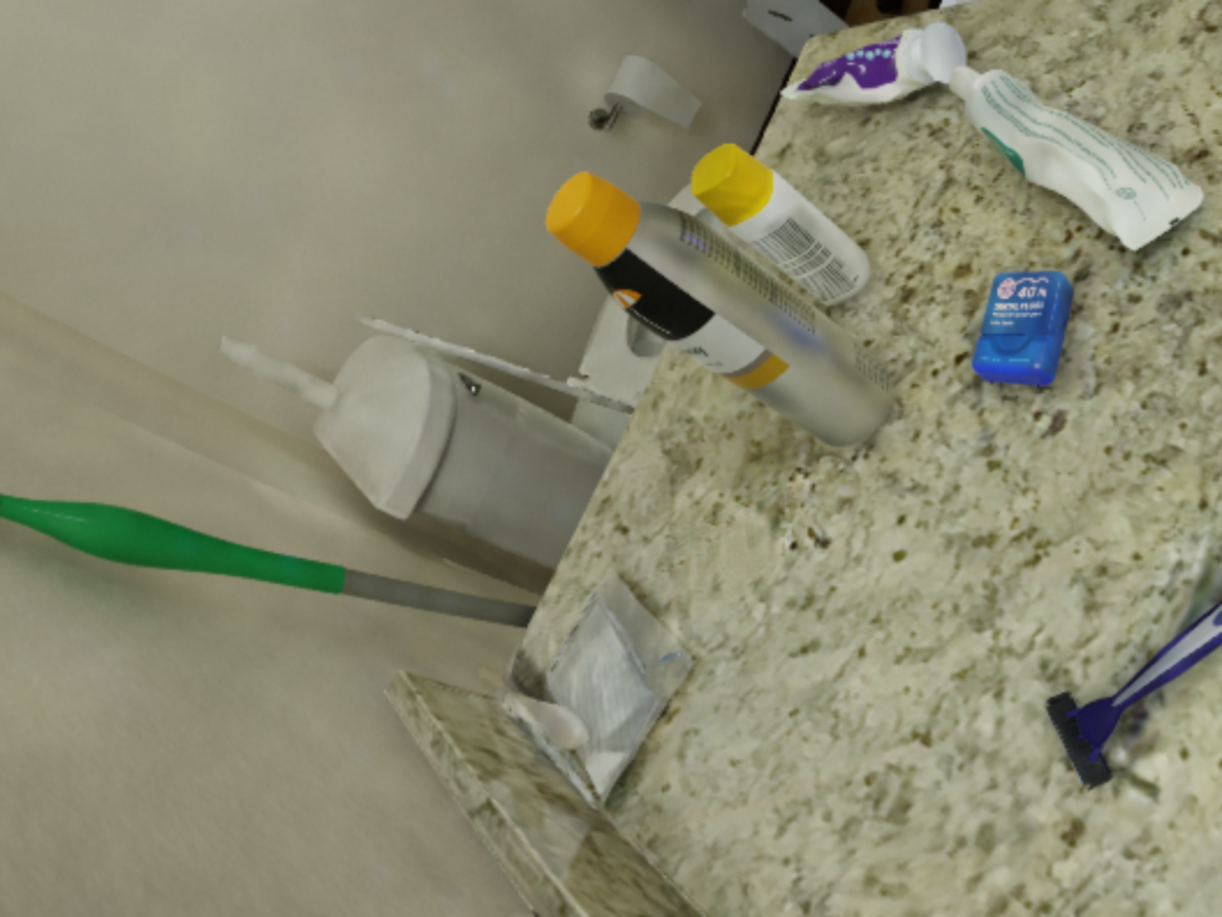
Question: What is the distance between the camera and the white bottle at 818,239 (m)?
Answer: 0.423

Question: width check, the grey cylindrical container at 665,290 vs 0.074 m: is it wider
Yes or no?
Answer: No

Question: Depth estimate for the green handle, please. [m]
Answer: 0.446

